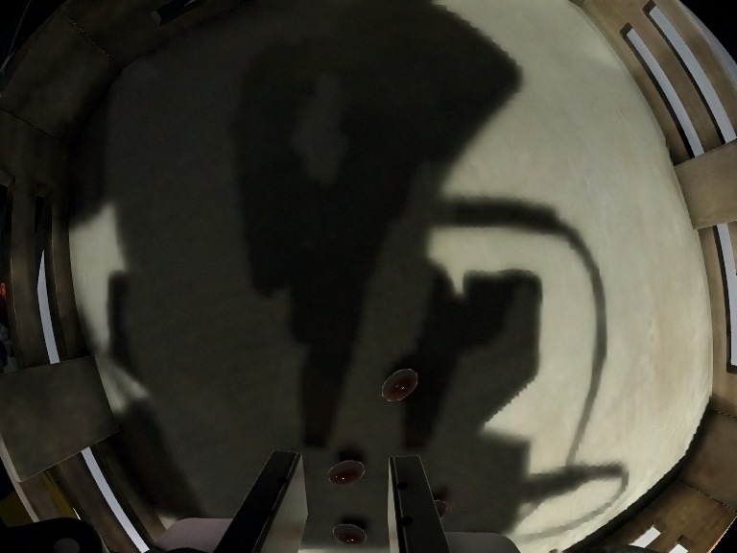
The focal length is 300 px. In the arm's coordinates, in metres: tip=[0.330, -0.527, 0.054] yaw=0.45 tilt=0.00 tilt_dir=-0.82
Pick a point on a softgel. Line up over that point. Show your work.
Softgel: at (336, 474)
Going straight down, the gripper lands at: (348, 472)
Gap right in the image ≈ -0.004 m
Gap up in the image ≈ 0.000 m
Image right, in the arm's axes = (cos(yaw), sin(yaw)) = (cos(0.45), sin(0.45)) = (0.900, 0.435)
Image up, in the arm's axes = (-sin(yaw), cos(yaw)) = (-0.435, 0.900)
Move = gap right * image right + gap up * image up = -0.004 * (0.900, 0.435) + 0.000 * (-0.435, 0.900) = (-0.004, -0.002) m
Target = tip + move = (0.330, -0.527) + (-0.004, -0.002) = (0.326, -0.529) m
Length of the move = sqrt((-0.004)^2 + (-0.002)^2) = 0.004 m
Already lined up (within 0.02 m)? 0.004 < 0.02, so yes
